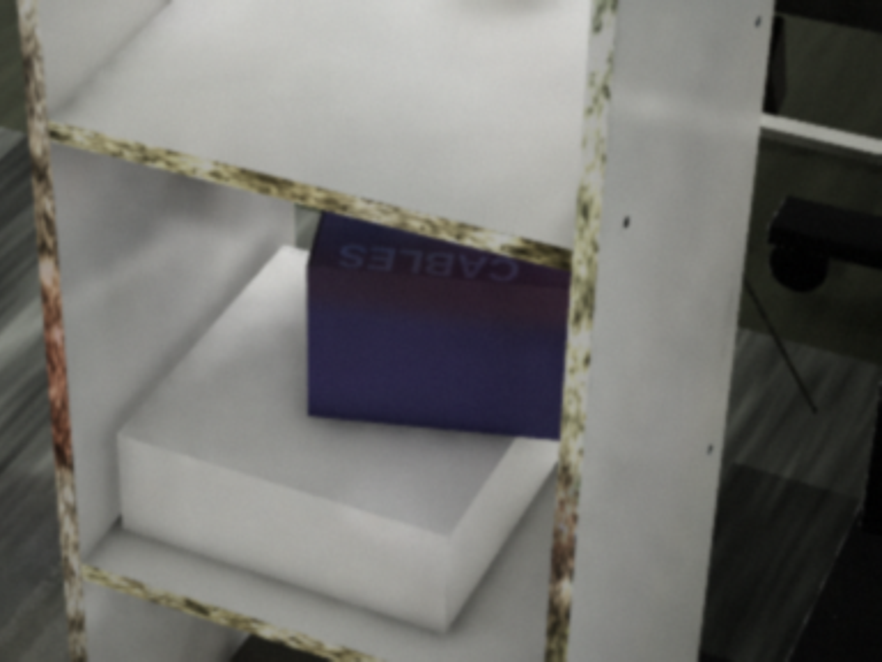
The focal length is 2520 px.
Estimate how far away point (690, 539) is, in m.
1.57
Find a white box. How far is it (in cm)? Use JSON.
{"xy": [361, 499], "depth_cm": 139.7}
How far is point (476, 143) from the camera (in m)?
1.27
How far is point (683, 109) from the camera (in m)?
1.27
